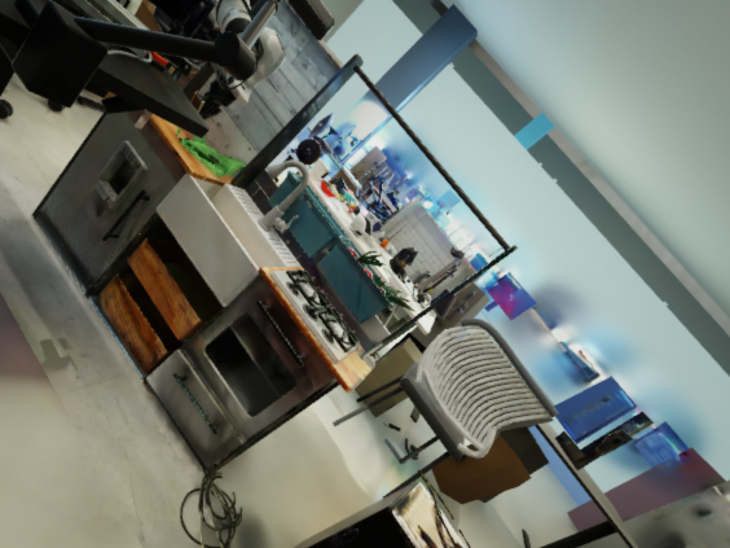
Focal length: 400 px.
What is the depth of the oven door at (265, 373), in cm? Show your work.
True span ≈ 32.4 cm
Opposite edges: (222, 314), (290, 407)
Span in pixels = √((290 − 222)² + (407 − 314)²) = 115 px
Distance = focal length × true span / span in pixels = 400 × 32.4 / 115 = 112.7 cm
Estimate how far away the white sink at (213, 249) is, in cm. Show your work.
True span ≈ 35.3 cm
Opposite edges: (171, 190), (243, 291)
Span in pixels = √((243 − 171)² + (291 − 190)²) = 124 px
Distance = focal length × true span / span in pixels = 400 × 35.3 / 124 = 113.9 cm
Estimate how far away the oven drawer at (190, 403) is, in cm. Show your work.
True span ≈ 33.2 cm
Opposite edges: (162, 362), (225, 454)
Span in pixels = √((225 − 162)² + (454 − 362)²) = 112 px
Distance = focal length × true span / span in pixels = 400 × 33.2 / 112 = 118.6 cm
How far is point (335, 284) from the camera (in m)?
1.230
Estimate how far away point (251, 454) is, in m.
1.441
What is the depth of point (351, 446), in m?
2.038
